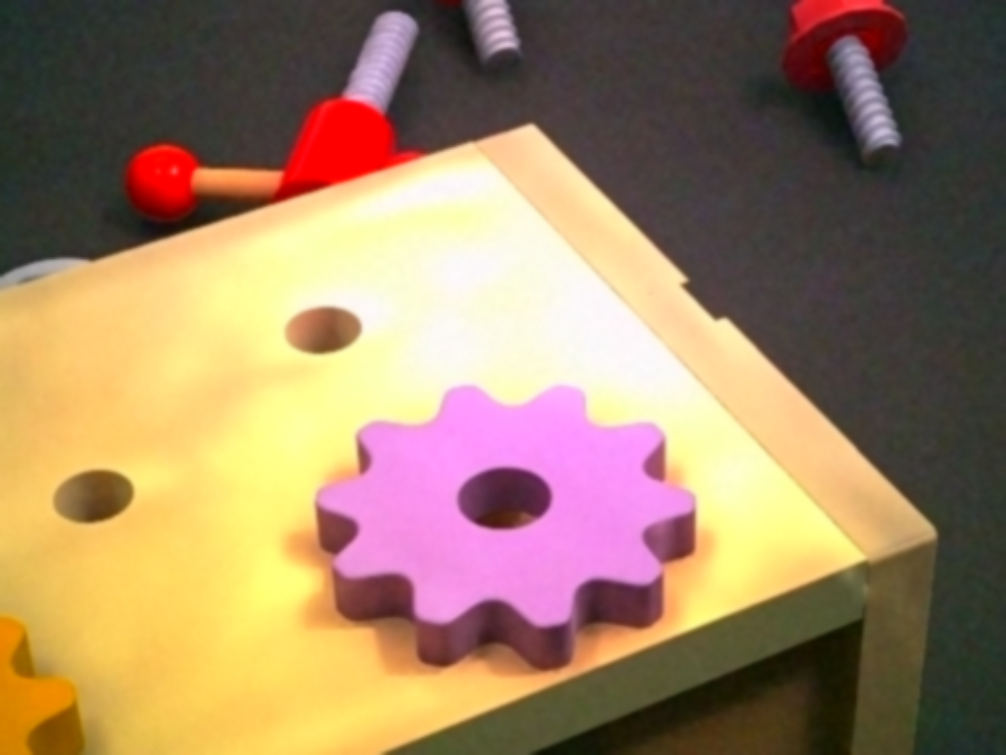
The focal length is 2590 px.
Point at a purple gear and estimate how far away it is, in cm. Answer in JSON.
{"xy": [403, 553], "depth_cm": 35.9}
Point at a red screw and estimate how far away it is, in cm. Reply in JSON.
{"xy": [838, 59], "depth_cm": 68.0}
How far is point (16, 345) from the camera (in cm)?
41.5
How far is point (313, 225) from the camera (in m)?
0.44
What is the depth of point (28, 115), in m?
0.71
